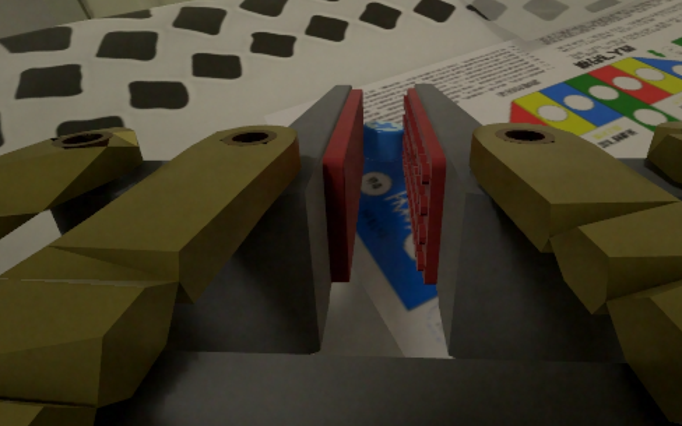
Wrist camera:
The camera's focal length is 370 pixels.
3D distance between pixel (115,250) and pixel (498,173) (mm) = 30
depth order pixel (396,158) vs pixel (498,173) - farther = pixel (396,158)
nearest pick (pixel (485,52), pixel (115,250)) = pixel (115,250)
dist pixel (289,119) to pixel (485,52) (mm) = 96
